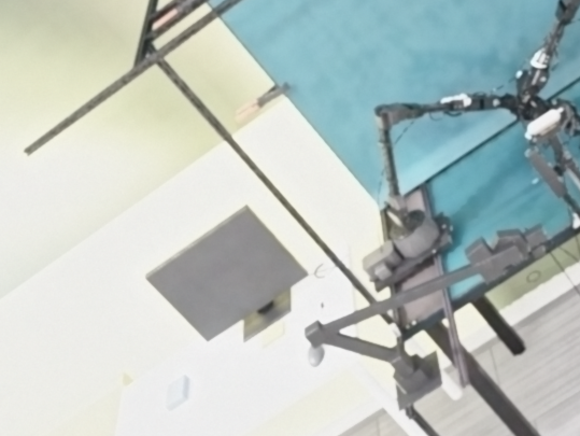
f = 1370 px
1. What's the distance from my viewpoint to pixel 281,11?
About 4.15 meters
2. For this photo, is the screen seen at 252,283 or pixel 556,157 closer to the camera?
Pixel 556,157
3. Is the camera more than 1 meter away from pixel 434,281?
Yes
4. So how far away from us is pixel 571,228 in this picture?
About 3.66 meters
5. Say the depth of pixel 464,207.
About 4.12 meters
